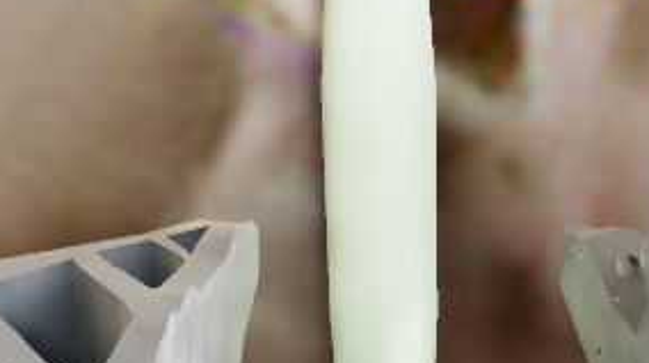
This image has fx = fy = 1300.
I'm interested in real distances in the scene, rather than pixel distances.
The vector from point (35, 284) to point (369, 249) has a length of 2 inches.
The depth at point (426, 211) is 5 inches.
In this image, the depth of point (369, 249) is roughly 5 inches.
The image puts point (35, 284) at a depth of 3 inches.
